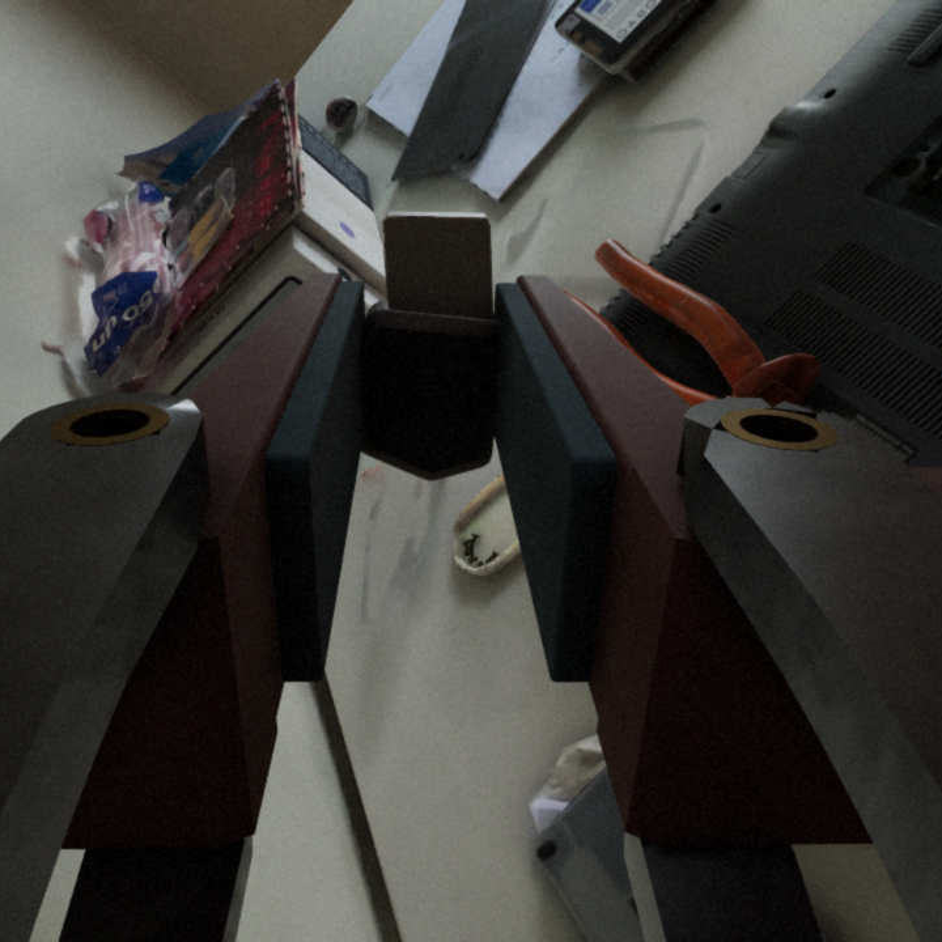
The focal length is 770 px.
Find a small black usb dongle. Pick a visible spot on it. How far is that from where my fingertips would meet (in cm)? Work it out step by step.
Where the fingertips would meet: pixel (429, 353), depth: about 10.7 cm
Small black usb dongle: pixel (414, 421), depth: about 10.3 cm
Ahead = object depth - fingertip depth = 10.3 - 10.7 = -0.4 cm
Right of the fingertips: about -0.2 cm
Down from the fingertips: about 1.0 cm
Straight-line distance = sqrt(ahead^2 + right^2 + down^2) = sqrt((-0.4)^2 + (-0.2)^2 + 1.0^2) = 1.1 cm
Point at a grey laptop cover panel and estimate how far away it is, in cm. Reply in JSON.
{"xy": [467, 60], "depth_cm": 61.1}
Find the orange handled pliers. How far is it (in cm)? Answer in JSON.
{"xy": [803, 373], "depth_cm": 26.9}
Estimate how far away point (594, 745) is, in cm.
30.4
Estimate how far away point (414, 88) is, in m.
0.661
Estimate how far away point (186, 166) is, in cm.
74.0
